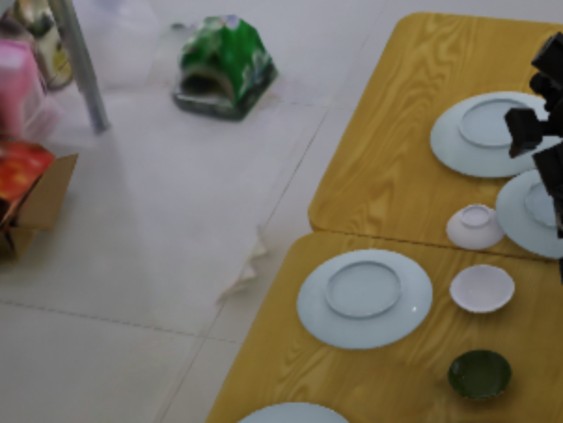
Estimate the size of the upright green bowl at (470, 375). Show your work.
Real size ≈ 9.0 cm
Opposite edges: (447, 375), (512, 375)
Apparent size = 512 − 447 = 65 px
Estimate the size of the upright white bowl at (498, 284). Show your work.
Real size ≈ 9.7 cm
Opposite edges: (449, 288), (514, 288)
Apparent size = 514 − 449 = 65 px
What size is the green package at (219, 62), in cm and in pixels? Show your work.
Real size ≈ 24.7 cm
Opposite edges: (192, 100), (249, 24)
Apparent size = √((249 − 192)² + (100 − 24)²) = 95 px
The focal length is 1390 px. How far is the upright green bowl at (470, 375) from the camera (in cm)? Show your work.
Depth = focal length × real size / apparent size = 1390 × 9.0 / 65 = 192.5 cm
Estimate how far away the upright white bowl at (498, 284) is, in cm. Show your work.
Depth = focal length × real size / apparent size = 1390 × 9.7 / 65 = 207.4 cm
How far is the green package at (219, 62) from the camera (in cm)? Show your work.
Depth = focal length × real size / apparent size = 1390 × 24.7 / 95 = 361.4 cm
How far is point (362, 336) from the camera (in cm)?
204.0
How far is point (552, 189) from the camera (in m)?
1.848
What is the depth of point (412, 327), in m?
2.053
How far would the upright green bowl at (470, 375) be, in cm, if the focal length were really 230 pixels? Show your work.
Depth = focal length × real size / apparent size = 230 × 9.0 / 65 = 31.8 cm
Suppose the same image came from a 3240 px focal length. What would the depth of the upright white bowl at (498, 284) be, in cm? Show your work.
Depth = focal length × real size / apparent size = 3240 × 9.7 / 65 = 483.5 cm
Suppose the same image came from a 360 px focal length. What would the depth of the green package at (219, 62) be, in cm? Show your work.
Depth = focal length × real size / apparent size = 360 × 24.7 / 95 = 93.6 cm
